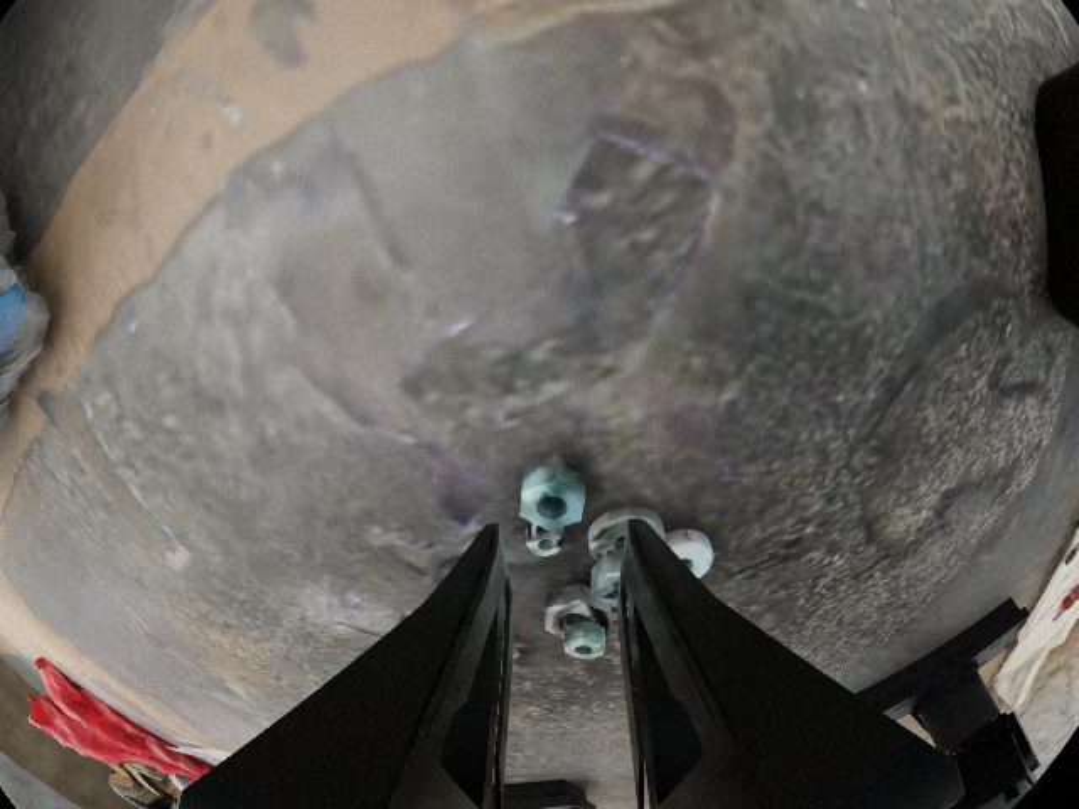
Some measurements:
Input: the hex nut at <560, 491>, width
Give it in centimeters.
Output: 1.6 cm
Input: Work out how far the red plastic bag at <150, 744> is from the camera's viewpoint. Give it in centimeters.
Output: 38.1 cm
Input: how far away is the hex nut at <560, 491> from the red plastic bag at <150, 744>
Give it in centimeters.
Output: 84.7 cm
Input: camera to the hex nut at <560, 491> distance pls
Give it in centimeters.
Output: 11.0 cm
